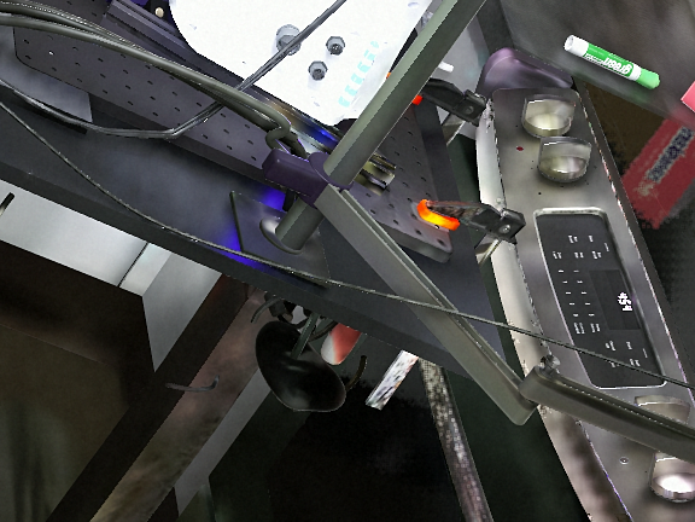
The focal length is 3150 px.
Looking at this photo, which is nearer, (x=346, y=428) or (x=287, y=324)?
(x=287, y=324)

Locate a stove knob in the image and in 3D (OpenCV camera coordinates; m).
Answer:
[570,152], at (0.229, -0.111, 3.228)

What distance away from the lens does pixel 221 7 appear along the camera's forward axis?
283.6cm

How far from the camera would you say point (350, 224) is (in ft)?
8.753

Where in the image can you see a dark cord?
(167,64)

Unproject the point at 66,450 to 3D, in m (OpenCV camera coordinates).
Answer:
(-0.360, 0.243, 4.045)

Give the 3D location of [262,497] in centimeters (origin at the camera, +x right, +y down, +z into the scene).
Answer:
(-9.4, 26.2, 349.2)

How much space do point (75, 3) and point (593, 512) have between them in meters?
0.659

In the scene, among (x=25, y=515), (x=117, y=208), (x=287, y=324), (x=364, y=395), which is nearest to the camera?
(x=117, y=208)

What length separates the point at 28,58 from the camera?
8.890ft

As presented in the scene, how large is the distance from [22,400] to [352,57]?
1.344 metres

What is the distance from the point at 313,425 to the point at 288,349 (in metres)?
0.556

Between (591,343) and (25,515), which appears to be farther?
(25,515)

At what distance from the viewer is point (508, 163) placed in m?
3.246

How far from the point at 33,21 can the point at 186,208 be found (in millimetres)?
206

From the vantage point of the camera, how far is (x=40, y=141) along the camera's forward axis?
103.89 inches

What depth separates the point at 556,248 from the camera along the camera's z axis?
314.3cm

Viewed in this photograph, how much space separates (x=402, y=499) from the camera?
3208 millimetres

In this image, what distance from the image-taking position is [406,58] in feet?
8.628
